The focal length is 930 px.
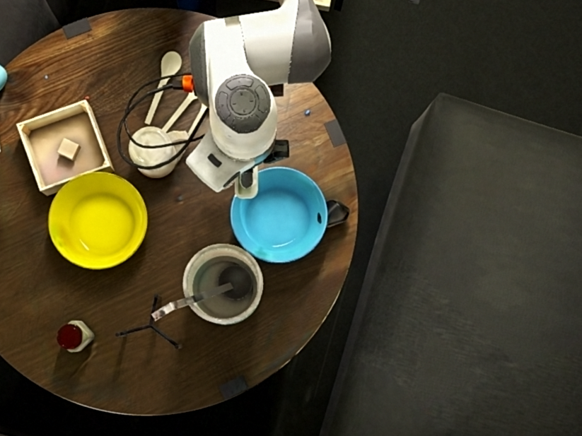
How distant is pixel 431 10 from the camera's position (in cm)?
289.5

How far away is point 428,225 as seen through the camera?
244.3cm

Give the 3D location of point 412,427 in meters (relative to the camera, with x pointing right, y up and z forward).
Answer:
(0.308, -0.529, 2.366)

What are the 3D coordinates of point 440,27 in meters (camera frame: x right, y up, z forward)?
(0.463, 0.592, 2.889)

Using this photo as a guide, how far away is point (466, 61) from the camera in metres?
2.880

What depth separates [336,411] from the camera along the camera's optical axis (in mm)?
2463

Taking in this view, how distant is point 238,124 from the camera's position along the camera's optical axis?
1.140 meters

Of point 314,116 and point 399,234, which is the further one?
point 399,234

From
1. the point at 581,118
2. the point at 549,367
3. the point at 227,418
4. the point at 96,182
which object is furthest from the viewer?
the point at 581,118

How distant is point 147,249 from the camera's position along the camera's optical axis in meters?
1.736

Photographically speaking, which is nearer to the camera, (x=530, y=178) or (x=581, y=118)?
(x=530, y=178)

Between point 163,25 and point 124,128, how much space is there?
0.216 m

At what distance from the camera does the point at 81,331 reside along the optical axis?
1.613 metres

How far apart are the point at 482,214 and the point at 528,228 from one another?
126mm

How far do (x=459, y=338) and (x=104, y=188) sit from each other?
1091 millimetres

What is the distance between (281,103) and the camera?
5.847 feet

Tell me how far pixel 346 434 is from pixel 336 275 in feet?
2.614
